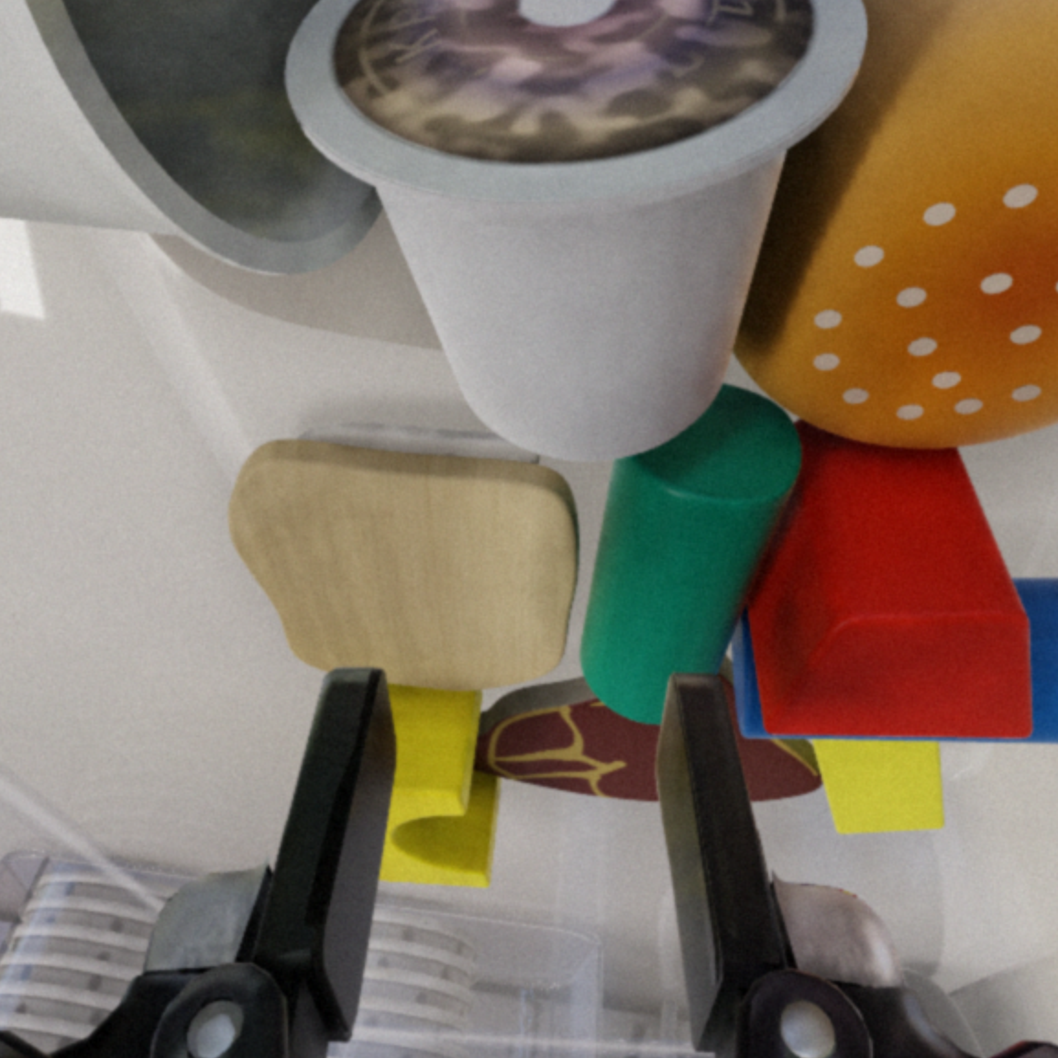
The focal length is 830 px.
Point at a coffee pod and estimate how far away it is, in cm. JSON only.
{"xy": [503, 112], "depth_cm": 6.4}
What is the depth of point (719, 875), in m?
0.09
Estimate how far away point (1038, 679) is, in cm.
14.1
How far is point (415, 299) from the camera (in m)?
0.12
